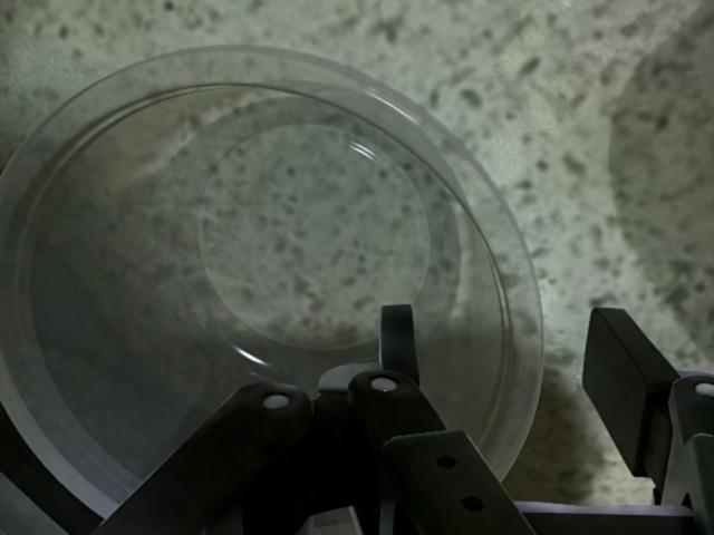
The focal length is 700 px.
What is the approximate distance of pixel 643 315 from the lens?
230mm

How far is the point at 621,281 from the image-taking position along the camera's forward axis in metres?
0.23

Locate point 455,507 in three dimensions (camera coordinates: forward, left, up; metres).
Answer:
(0.086, -0.012, -0.030)

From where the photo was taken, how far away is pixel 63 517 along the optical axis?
0.29 meters

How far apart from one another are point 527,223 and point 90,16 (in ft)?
0.50

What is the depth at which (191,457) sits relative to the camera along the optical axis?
0.337ft

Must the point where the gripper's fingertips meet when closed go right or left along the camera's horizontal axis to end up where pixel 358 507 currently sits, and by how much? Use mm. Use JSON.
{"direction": "left", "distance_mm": 33}

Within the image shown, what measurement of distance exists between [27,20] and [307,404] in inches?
6.82

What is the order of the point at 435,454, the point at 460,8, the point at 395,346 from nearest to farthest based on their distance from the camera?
the point at 435,454 → the point at 395,346 → the point at 460,8

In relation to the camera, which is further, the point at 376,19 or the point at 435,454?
the point at 376,19

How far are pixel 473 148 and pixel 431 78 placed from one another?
0.99 inches

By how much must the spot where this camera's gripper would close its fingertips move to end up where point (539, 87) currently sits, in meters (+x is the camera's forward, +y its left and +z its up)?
(0.036, -0.020, 0.071)

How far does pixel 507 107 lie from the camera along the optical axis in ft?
0.69

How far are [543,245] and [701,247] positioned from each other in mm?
48

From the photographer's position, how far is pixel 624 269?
225 millimetres

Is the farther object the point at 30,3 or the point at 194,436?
the point at 30,3

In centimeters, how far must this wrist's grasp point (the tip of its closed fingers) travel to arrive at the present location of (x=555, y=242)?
6.6

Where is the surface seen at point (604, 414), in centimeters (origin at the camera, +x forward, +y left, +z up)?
(15.7, -5.5, -3.3)

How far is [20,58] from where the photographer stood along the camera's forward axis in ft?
0.74

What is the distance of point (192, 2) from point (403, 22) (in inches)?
2.53

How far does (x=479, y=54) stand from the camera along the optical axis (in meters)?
0.21

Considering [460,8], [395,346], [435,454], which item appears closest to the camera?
[435,454]

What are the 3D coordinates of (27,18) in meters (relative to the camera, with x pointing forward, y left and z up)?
(0.220, 0.104, 0.079)

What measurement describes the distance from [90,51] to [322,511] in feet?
0.55

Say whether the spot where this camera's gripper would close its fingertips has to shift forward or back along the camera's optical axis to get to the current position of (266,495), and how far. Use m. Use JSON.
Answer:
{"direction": "back", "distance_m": 0.050}

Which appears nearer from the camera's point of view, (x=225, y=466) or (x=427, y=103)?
(x=225, y=466)

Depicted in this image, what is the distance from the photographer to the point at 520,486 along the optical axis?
10.33 inches
